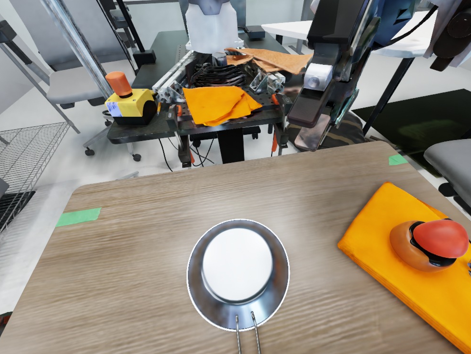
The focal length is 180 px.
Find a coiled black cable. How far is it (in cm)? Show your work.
Pixel: (237, 71)
Opposite edges: (193, 75), (245, 74)
Span in pixels = √((245 - 193)² + (75 - 74)²) = 52 px
Physical span ≈ 14.8 cm
Distance from the camera = focal length × physical span / span in pixels = 180 × 14.8 / 52 = 51.2 cm
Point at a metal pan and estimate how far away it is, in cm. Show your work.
Pixel: (220, 282)
Opposite edges: (186, 279), (280, 306)
Span in pixels = √((280 - 186)² + (306 - 279)²) = 98 px
Physical span ≈ 11.9 cm
Distance from the camera = focal length × physical span / span in pixels = 180 × 11.9 / 98 = 21.9 cm
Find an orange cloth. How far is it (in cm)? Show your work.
Pixel: (219, 101)
Opposite edges: (188, 107), (260, 104)
Span in pixels = √((260 - 188)² + (107 - 104)²) = 72 px
Physical span ≈ 17.6 cm
Distance from the camera = focal length × physical span / span in pixels = 180 × 17.6 / 72 = 44.0 cm
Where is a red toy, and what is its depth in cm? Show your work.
Pixel: (436, 243)
Opposite edges: (441, 219), (441, 256)
Span in pixels = 256 - 219 = 37 px
Physical span ≈ 3.9 cm
Distance from the camera = focal length × physical span / span in pixels = 180 × 3.9 / 37 = 19.0 cm
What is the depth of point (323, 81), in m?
0.123
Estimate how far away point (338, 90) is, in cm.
17.1
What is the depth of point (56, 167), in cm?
133.4
